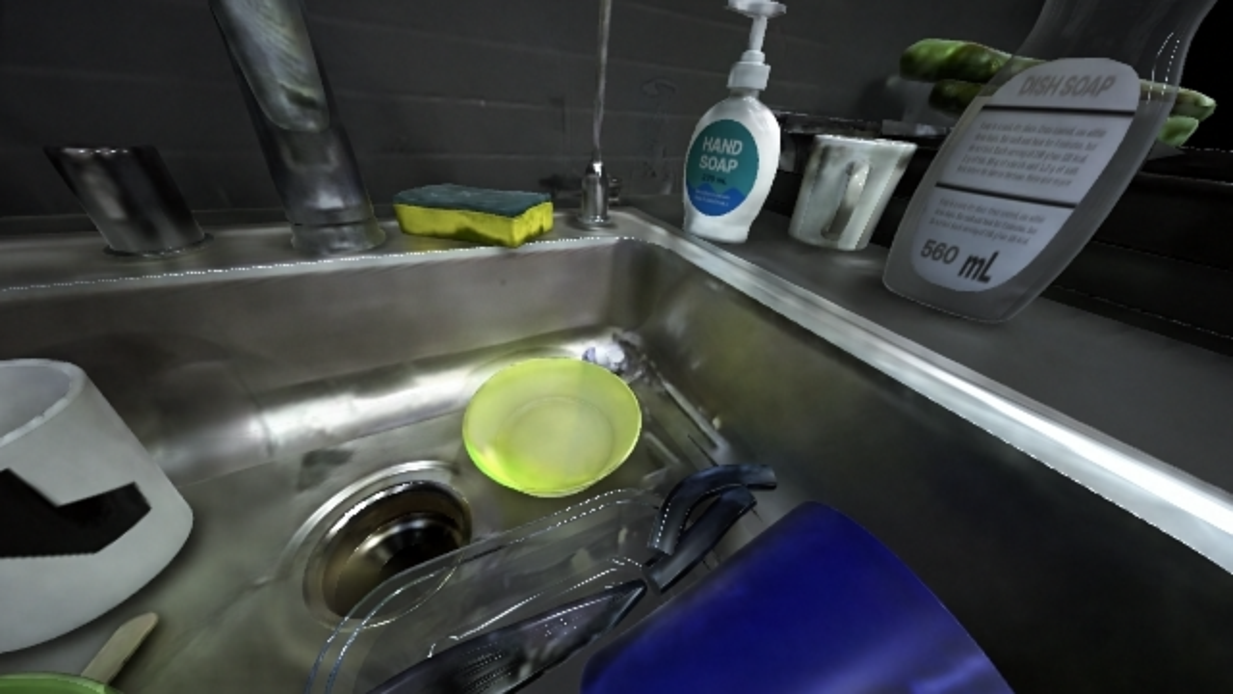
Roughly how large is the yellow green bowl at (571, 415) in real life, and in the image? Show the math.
Real size ≈ 12.3 cm
Edge pixels: (462, 427), (641, 427)
Size in the image = 641 − 462 = 179 px
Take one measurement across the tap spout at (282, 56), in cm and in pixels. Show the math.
Real size ≈ 3.8 cm
Edge pixels: (245, 75), (310, 43)
Size in the image = √((310 − 245)² + (75 − 43)²) = 72 px
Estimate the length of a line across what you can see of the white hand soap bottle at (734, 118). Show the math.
Real size ≈ 6.0 cm
Edge pixels: (707, 112), (780, 130)
Size in the image = √((780 − 707)² + (130 − 112)²) = 75 px
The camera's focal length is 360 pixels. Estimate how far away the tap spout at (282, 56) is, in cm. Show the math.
Depth = focal length × real size ÷ size in the image = 360 × 3.8 ÷ 72 = 19.0 cm
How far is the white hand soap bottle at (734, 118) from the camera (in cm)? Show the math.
Depth = focal length × real size ÷ size in the image = 360 × 6.0 ÷ 75 = 28.8 cm
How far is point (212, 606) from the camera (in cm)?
18.7
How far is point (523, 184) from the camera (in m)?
0.423
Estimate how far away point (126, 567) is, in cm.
17.9
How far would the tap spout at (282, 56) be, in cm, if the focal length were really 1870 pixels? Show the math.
Depth = focal length × real size ÷ size in the image = 1870 × 3.8 ÷ 72 = 98.7 cm
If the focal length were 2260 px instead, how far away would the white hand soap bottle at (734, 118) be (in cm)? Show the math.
Depth = focal length × real size ÷ size in the image = 2260 × 6.0 ÷ 75 = 180.8 cm
